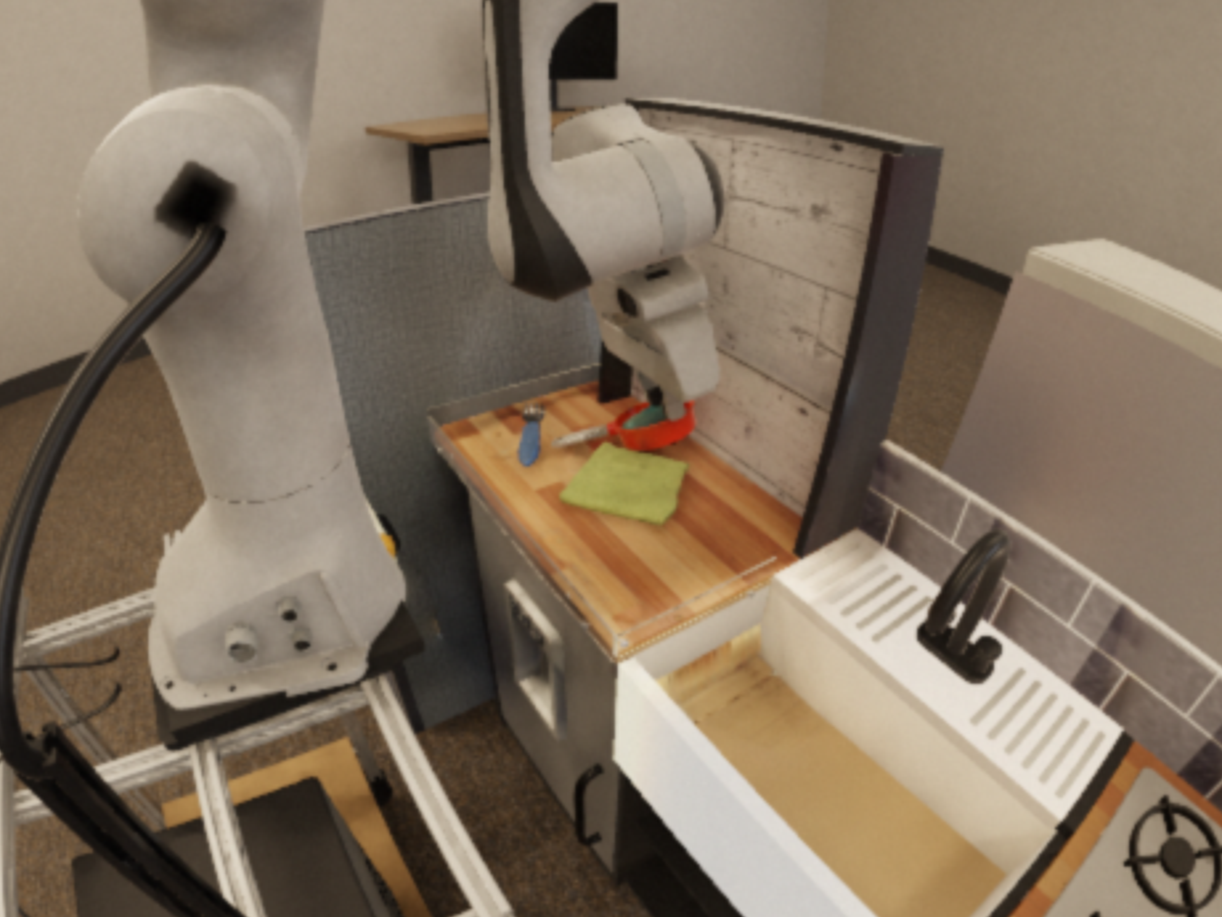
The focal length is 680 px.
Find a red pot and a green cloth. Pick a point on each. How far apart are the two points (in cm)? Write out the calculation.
Red pot: at (650, 441), depth ~ 69.3 cm
Green cloth: at (616, 473), depth ~ 67.4 cm
Difference across the image ~ 4.9 cm
Depth difference = 69.3 - 67.4 = 1.9 cm
Straight-line distance = sqrt(difference across the image**2 + depth difference**2) = sqrt(4.9**2 + 1.9**2) = 5.3 cm
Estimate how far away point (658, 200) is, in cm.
44.7
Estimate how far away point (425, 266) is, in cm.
71.3
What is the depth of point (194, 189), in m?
0.22
